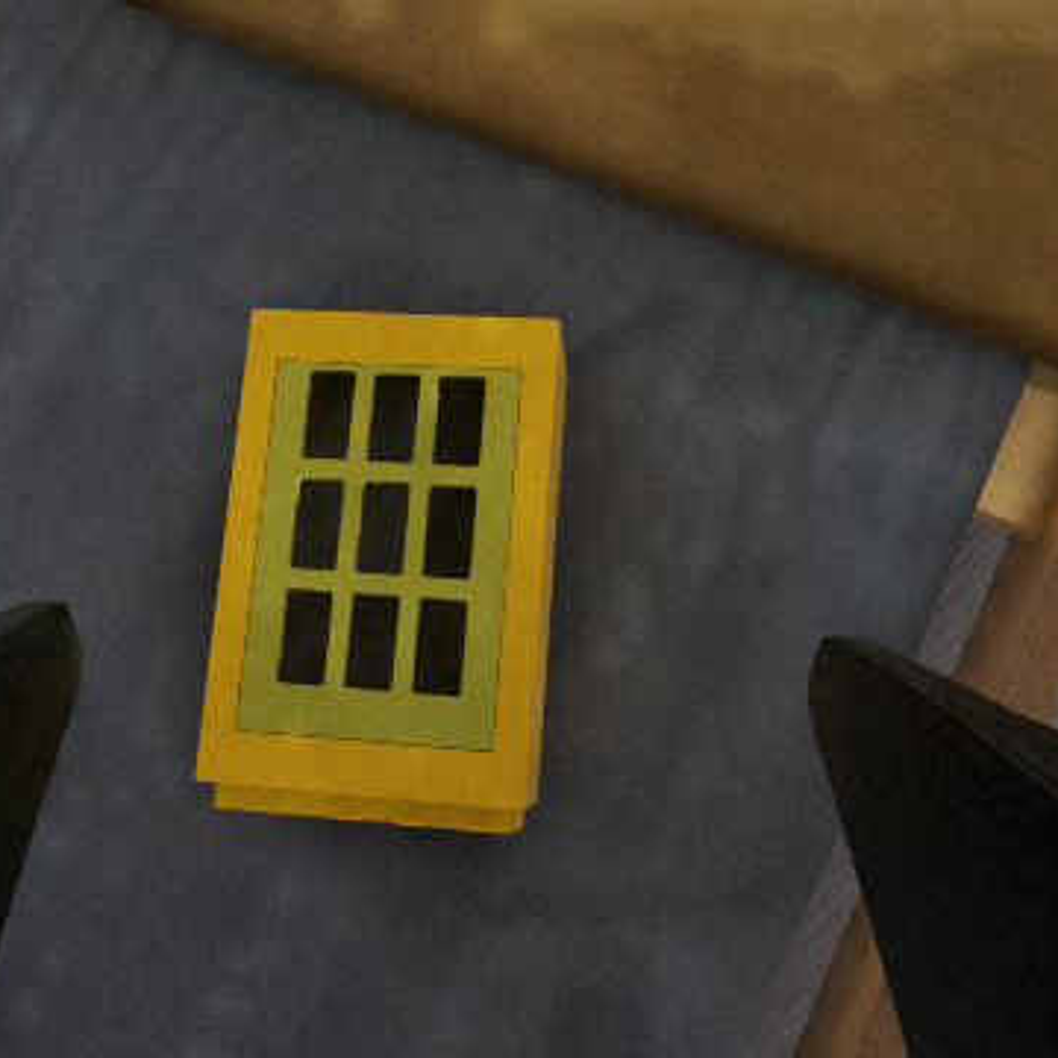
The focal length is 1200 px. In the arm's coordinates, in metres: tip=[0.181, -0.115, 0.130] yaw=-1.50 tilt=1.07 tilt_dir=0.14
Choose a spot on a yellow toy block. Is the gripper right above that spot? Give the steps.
Yellow toy block: at (442, 789)
Going straight down, the gripper lands at: (520, 673)
Error right in the picture ≈ -0.015 m
Error up in the picture ≈ -0.021 m
Picture right, in the arm's axes = (cos(yaw), sin(yaw)) = (cos(-1.50), sin(-1.50)) = (0.071, -0.997)
Picture up, in the arm's axes = (-sin(yaw), cos(yaw)) = (0.997, 0.071)
Move = error right × picture right + error up × picture up = -0.015 × (0.071, -0.997) + (-0.021) × (0.997, 0.071) = (-0.022, 0.013) m
Target = tip + move = (0.181, -0.115) + (-0.022, 0.013) = (0.159, -0.102) m
Length of the move = √((-0.022)² + 0.013²) = 0.026 m
Lined up (within 0.02 m)? 0.026 ≥ 0.02, so no
